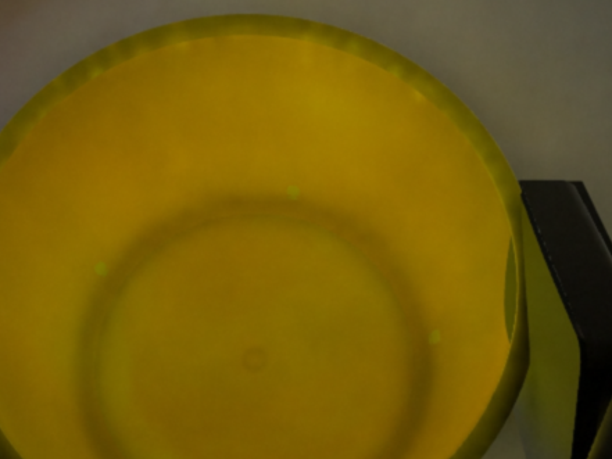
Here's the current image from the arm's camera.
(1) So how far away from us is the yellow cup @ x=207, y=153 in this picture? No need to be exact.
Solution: 15 cm
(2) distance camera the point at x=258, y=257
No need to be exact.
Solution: 16 cm
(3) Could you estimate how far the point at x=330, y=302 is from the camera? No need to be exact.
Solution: 16 cm
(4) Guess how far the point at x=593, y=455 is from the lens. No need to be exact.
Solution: 8 cm
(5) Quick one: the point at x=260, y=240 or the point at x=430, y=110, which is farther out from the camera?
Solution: The point at x=260, y=240
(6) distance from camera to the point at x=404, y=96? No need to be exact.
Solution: 14 cm
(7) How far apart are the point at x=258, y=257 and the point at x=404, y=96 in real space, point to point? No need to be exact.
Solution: 3 cm
